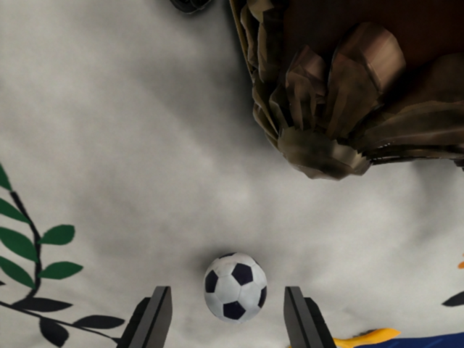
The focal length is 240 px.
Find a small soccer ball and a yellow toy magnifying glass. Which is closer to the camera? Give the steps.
Small soccer ball: pixel (233, 272), depth ≈ 12.0 cm
Yellow toy magnifying glass: pixel (376, 336), depth ≈ 18.7 cm
Comparison: 12.0 < 18.7
Answer: small soccer ball
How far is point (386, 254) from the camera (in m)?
0.14
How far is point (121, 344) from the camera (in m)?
0.10
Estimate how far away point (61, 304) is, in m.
0.17
